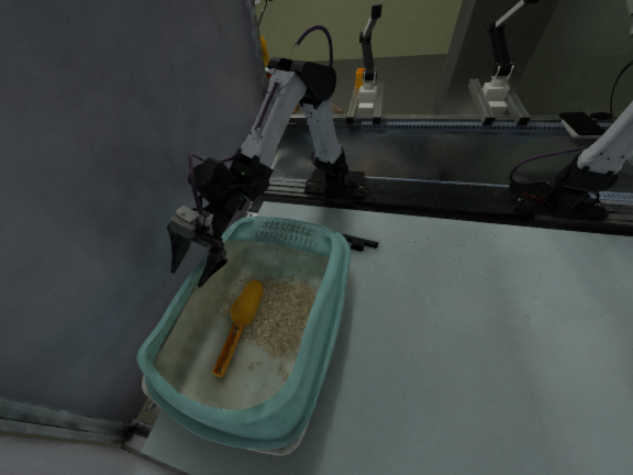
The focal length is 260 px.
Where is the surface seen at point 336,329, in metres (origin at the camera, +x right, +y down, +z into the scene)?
(0.030, 0.175, 0.509)

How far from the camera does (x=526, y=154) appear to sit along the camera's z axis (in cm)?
100.1

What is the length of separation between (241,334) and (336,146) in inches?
21.79

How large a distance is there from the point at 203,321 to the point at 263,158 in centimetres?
40.6

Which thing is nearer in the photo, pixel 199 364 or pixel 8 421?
pixel 8 421

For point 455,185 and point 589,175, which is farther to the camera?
point 455,185

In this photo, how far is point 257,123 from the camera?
51.6cm

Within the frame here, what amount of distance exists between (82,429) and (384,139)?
1213 millimetres

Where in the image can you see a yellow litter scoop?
(245, 315)

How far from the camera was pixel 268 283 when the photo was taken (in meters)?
0.675

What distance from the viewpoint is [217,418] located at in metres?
0.358

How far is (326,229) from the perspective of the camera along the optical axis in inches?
26.24

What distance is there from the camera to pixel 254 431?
1.221 ft

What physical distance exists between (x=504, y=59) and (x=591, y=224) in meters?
0.719

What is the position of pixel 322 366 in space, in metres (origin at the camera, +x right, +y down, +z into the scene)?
(0.003, 0.223, 0.458)

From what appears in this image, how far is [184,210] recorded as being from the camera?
16.72 inches

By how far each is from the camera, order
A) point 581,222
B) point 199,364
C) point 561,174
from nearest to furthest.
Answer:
1. point 199,364
2. point 561,174
3. point 581,222

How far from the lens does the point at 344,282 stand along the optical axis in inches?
22.34
